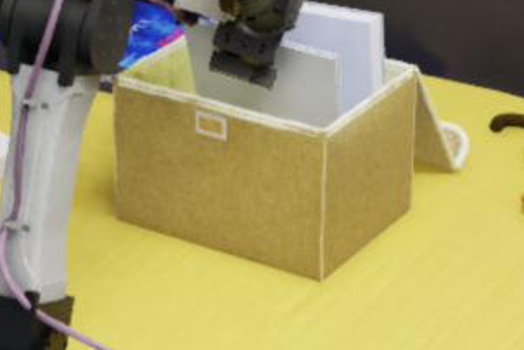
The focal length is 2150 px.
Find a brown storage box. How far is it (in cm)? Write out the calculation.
Location: (230, 153)
Endpoints: (114, 142), (412, 177)
Apparent span = √((412 − 114)² + (177 − 142)²) = 300 px
Physical span ≈ 32.0 cm
Depth = focal length × physical span / apparent span = 2150 × 32.0 / 300 = 229.3 cm
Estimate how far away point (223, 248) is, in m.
2.233
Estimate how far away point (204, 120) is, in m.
2.184
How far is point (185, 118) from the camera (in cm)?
219.9
